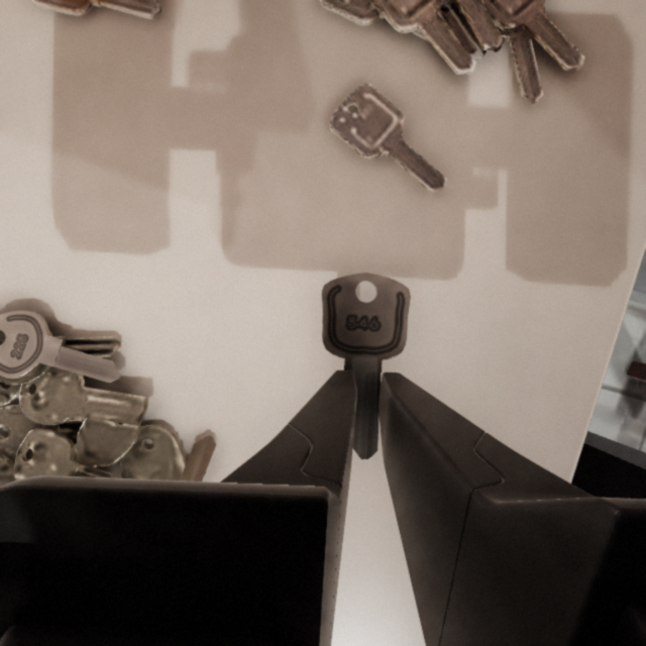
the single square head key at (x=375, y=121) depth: 15.4 cm.
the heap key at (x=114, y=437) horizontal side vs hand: Left.
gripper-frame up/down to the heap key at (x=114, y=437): Down 3.5 cm.
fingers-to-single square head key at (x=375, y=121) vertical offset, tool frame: Up 6.4 cm.
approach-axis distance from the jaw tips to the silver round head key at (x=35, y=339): 4.2 cm.
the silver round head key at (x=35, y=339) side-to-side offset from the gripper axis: Left 10.7 cm.
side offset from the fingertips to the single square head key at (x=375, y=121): Right 0.9 cm.
